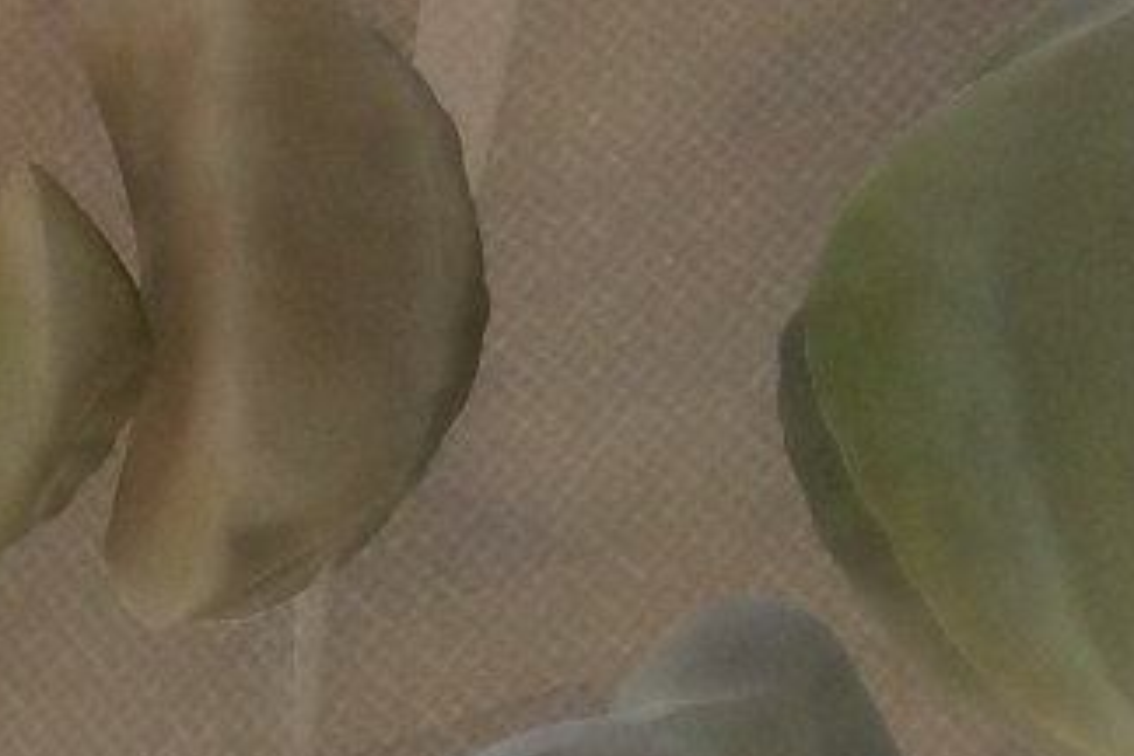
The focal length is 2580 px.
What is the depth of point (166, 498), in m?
0.18
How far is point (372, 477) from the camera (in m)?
0.18
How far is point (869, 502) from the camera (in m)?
0.18
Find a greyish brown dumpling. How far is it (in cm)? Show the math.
Location: (201, 96)
Opposite edges: (137, 244), (479, 221)
Apparent size = sqrt((479 - 137)^2 + (244 - 221)^2) = 343 px
Physical size ≈ 2.5 cm
Distance from the camera = focal length * physical size / apparent size = 2580 * 2.5 / 343 = 18.8 cm
